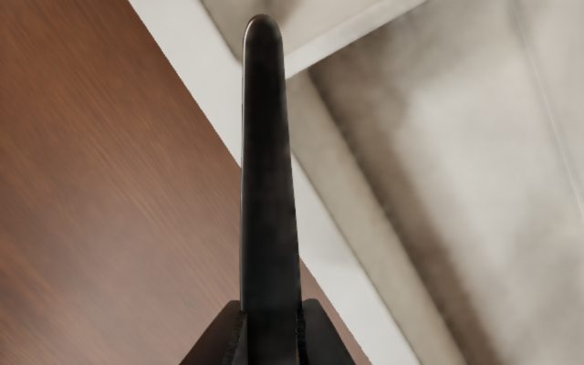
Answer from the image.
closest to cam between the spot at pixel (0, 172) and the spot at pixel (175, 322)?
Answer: the spot at pixel (0, 172)
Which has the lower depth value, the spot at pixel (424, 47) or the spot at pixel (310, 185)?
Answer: the spot at pixel (310, 185)
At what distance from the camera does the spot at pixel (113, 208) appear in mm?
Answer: 207 millimetres
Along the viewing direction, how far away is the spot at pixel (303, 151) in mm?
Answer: 145 millimetres
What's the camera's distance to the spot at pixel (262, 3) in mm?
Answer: 157 millimetres
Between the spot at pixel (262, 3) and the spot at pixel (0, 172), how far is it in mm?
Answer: 133 millimetres
